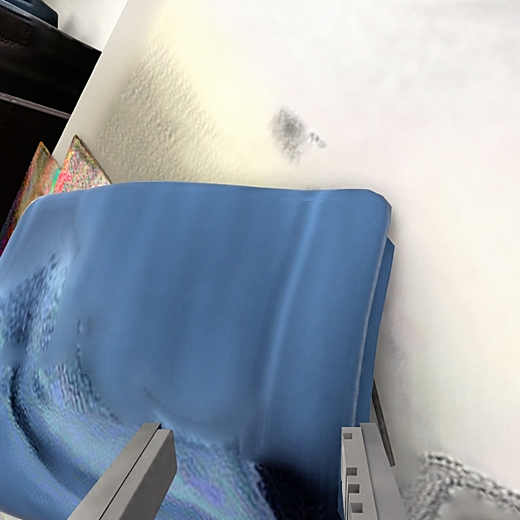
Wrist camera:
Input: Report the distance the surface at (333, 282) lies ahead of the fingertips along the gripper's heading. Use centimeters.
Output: ~4.6 centimeters
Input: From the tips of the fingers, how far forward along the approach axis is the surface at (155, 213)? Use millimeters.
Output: ~80 millimeters
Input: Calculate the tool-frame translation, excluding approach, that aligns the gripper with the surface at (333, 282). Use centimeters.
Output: 1.8 centimeters to the right, then 2.5 centimeters up
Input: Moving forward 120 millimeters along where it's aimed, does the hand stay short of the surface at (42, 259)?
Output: no
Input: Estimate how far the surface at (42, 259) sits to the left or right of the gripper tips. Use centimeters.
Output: 10.3 centimeters to the left
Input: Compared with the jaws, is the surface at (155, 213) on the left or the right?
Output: left
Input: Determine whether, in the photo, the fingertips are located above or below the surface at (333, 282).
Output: below
